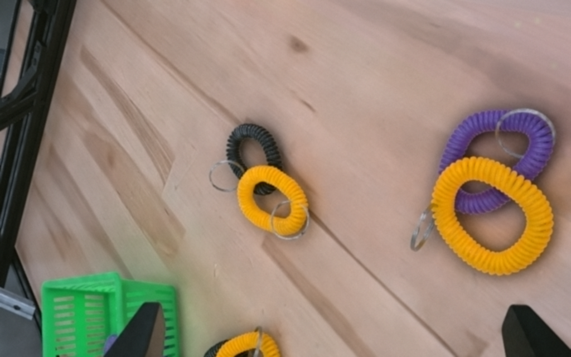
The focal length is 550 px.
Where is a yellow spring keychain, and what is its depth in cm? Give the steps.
Location: (500, 174)
Edge pixels: (432, 199), (549, 234)
Size in pixels = sqrt((549 - 432)^2 + (234 - 199)^2) = 122 px
Actual size: about 5.4 cm
Distance from the camera = focal length * actual size / size in pixels = 550 * 5.4 / 122 = 24.3 cm
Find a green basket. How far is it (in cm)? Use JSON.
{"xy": [127, 299], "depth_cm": 41.4}
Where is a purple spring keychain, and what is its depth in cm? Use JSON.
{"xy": [516, 120], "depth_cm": 24.2}
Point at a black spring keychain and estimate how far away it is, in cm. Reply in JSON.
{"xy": [262, 133], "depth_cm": 36.7}
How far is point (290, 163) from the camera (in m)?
0.362
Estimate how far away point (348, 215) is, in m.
0.324
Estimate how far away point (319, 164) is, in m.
0.343
